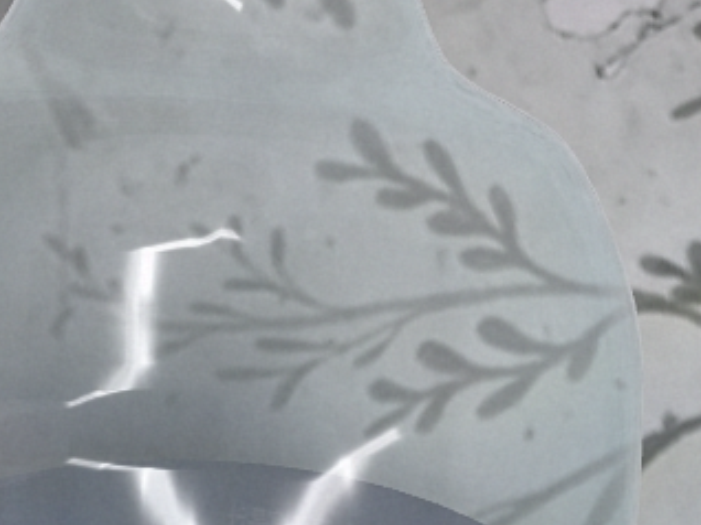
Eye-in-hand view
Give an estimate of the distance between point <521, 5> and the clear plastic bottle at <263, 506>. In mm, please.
88
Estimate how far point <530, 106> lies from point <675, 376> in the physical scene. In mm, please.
37
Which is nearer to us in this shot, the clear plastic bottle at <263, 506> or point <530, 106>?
clear plastic bottle at <263, 506>
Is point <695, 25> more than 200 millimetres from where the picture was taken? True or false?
false
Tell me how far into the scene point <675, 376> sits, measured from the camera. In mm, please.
129
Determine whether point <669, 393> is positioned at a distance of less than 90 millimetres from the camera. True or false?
false
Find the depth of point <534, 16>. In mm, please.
120
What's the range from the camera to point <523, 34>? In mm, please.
120
